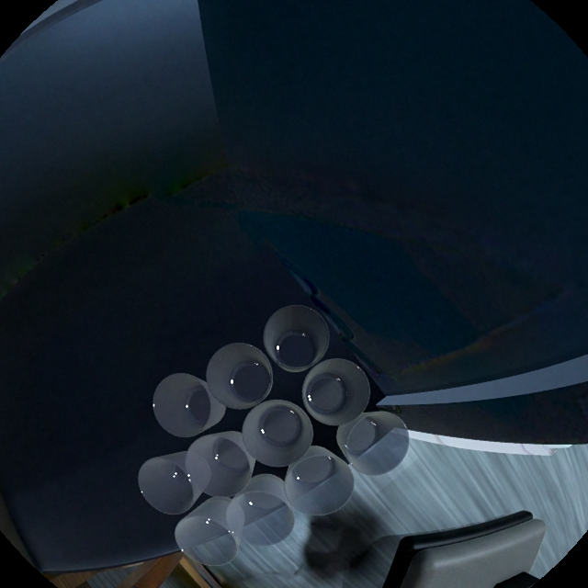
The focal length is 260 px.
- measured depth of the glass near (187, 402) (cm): 22
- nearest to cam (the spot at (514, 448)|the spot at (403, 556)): spot at (514, 448)
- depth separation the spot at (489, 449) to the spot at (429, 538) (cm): 25
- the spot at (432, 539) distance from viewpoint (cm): 36
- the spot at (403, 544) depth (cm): 38
